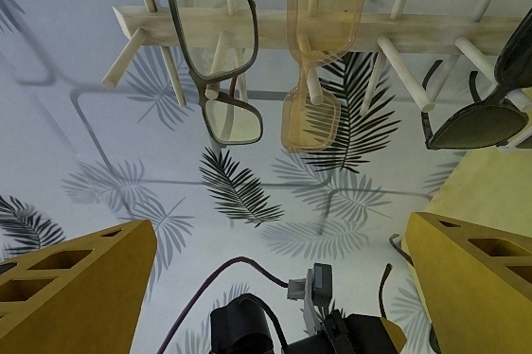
1. lateral/vertical alignment correction for the dark frame clear eyeglasses at <226, 52>
I need it in mm. Leave out the unit. Count left and down as positive.
28, -50
2. Looking at the image, how far left or right of the fingertips is the wooden display rack at <459, 31> in mm? Leave out the unit. Positive means left.
-142
3. Which way, and how far, should the hand shift sideways to be centered on the spot at <506, 160> in mm? Leave out the unit. Positive means left.
-281
4. Determine the axial distance between the fingertips and the wooden display rack at <459, 31>. I need it in mm. Leave out the unit.
148
